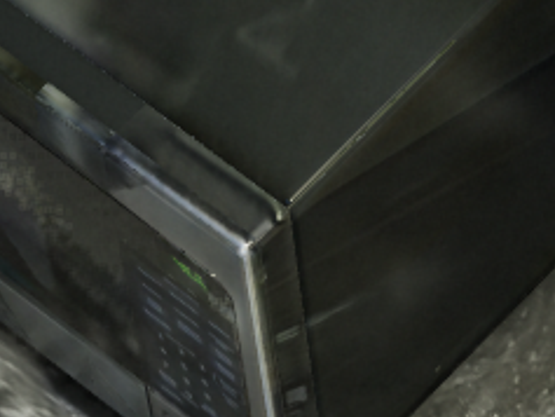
What distance is the surface at (64, 275) from the camera at (feet)? A rough figure will do. Leave out the unit.
10

How far off is the surface at (277, 390) from whoever took this picture (feet)? A rough figure will do. Leave out the unit.
9

From where this photo was taken, how far away is the surface at (225, 226) (feet)? A rough figure will do. Leave out the unit.
9

